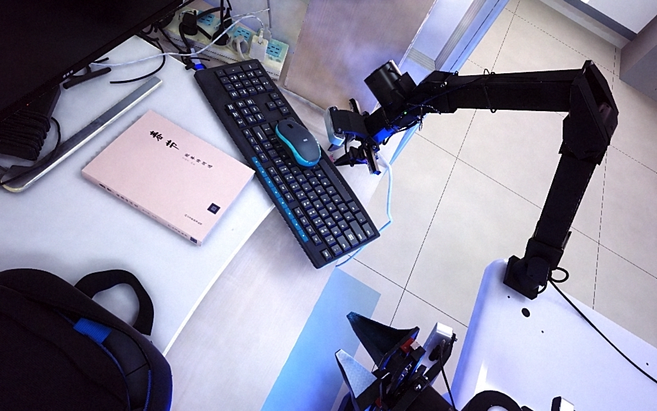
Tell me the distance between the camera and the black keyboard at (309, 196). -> 79.9cm or so.
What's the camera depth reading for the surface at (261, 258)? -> I'd say 79.7cm.
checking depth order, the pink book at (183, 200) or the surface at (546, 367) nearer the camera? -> The pink book at (183, 200) is closer to the camera.
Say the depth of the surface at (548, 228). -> 79.1cm from the camera.
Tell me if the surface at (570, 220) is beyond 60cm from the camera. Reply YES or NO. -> YES
